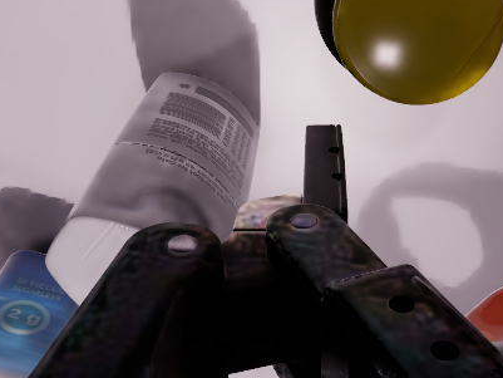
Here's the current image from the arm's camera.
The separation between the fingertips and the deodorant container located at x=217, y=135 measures 4 inches.
